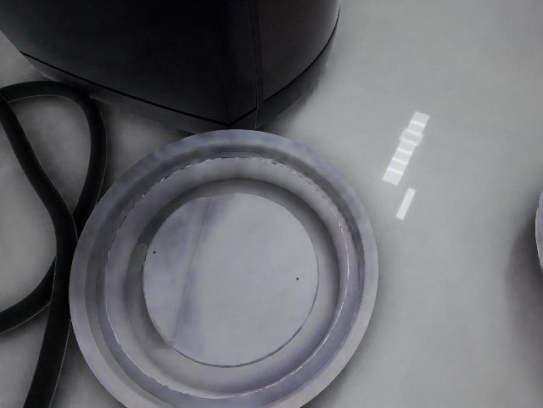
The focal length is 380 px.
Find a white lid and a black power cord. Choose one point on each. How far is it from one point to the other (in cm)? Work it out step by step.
White lid: at (217, 265), depth ≈ 12.9 cm
Black power cord: at (54, 354), depth ≈ 11.3 cm
Difference across the image ≈ 5.2 cm
Depth difference = 12.9 - 11.3 = 1.6 cm
Straight-line distance = sqrt(difference across the image^2 + depth difference^2) = sqrt(5.2^2 + 1.6^2) = 5.4 cm
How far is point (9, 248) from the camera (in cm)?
14.1
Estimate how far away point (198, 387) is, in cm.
11.4
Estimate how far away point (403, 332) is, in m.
0.117
